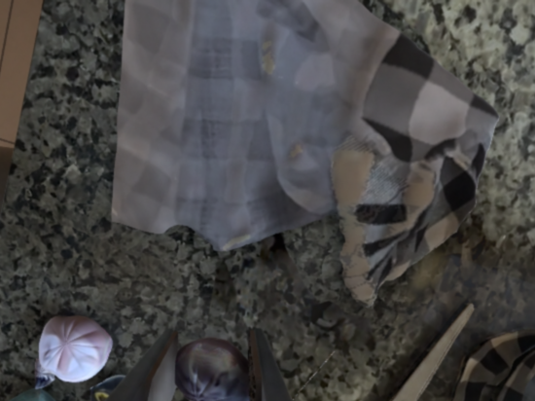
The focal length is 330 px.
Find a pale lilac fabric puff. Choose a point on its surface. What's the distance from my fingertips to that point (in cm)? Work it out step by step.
Where the fingertips would meet: at (213, 356), depth: about 15.6 cm
Pale lilac fabric puff: at (80, 351), depth: about 18.9 cm
Forward = object depth - fingertip depth = 18.9 - 15.6 = 3.3 cm
Right of the fingertips: about -7.8 cm
Down from the fingertips: about 1.0 cm
Total distance = sqrt(forward^2 + right^2 + down^2) = sqrt(3.3^2 + (-7.8)^2 + 1.0^2) = 8.5 cm
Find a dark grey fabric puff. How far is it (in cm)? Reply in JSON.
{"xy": [218, 393], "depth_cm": 13.4}
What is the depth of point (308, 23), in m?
0.184
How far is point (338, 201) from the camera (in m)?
0.198
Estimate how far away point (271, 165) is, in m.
0.196
